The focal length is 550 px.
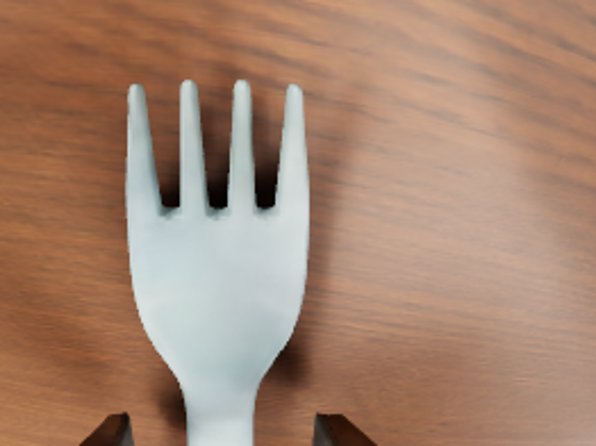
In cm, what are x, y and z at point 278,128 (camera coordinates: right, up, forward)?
(-0.2, 1.2, 7.0)

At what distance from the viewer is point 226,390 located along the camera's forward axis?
87mm

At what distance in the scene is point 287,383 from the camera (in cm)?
10.4

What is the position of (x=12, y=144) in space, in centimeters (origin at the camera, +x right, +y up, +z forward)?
(-3.7, 1.1, 6.6)

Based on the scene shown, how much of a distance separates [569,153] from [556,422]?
8.6 cm

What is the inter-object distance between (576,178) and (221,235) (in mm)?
56

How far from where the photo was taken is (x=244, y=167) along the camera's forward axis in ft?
0.204

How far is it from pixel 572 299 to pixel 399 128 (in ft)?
0.180

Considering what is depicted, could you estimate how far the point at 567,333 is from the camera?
0.105 meters

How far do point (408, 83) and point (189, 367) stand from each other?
0.178 ft

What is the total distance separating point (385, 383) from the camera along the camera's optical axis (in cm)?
10.7

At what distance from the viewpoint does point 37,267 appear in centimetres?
7.9

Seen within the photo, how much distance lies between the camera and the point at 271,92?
6.7 cm

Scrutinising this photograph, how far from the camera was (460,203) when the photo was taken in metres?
0.081
